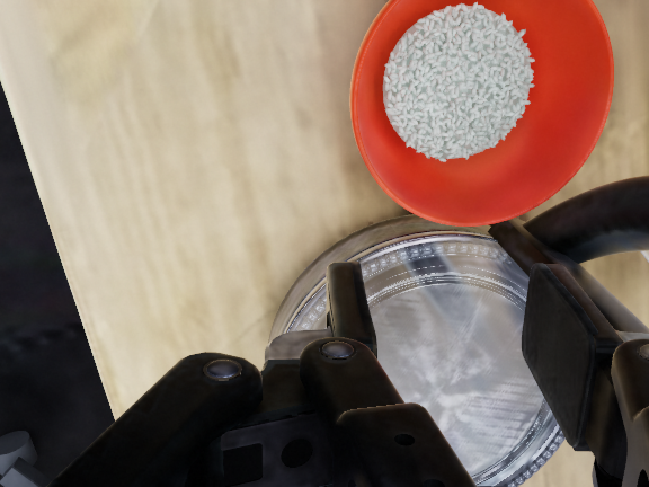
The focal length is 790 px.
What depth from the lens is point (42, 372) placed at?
1.20 m

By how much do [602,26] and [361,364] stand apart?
0.806 ft

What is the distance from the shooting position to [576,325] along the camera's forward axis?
0.14 meters

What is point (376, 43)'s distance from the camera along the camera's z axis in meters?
0.34

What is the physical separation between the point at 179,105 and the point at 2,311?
0.91 meters

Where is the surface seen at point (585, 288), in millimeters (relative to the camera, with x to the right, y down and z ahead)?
(97, 17, 302)

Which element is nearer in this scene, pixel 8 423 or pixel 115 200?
pixel 115 200

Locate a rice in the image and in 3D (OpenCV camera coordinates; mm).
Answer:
(449, 53), at (53, -82, 344)

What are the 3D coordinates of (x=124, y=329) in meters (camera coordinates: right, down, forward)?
(-0.099, 0.043, 0.390)

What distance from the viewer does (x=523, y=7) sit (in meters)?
0.34

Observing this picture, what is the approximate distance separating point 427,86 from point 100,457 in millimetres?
275

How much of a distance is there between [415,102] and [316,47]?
51 mm

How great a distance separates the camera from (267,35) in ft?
1.15

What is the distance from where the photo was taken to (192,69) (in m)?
0.35

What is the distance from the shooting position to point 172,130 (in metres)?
0.36

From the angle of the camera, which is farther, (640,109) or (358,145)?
(640,109)

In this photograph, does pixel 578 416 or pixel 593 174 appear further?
pixel 593 174

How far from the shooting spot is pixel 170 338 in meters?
0.40
